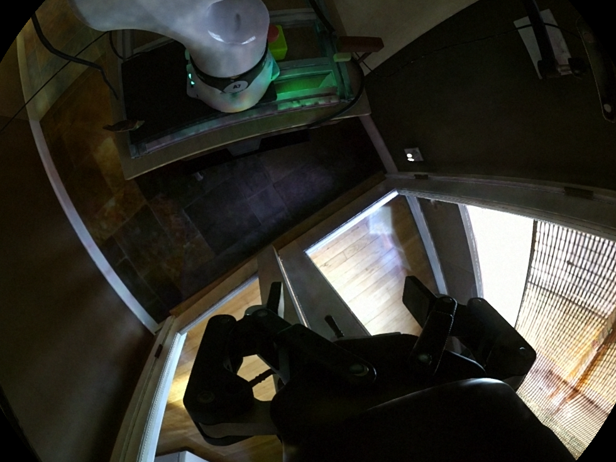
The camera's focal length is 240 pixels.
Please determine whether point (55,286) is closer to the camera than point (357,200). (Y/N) Y.
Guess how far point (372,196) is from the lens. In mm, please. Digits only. 1204
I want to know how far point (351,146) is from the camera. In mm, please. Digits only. 1292
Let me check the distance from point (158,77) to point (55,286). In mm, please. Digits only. 1020
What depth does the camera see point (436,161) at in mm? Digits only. 943
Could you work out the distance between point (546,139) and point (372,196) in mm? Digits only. 870
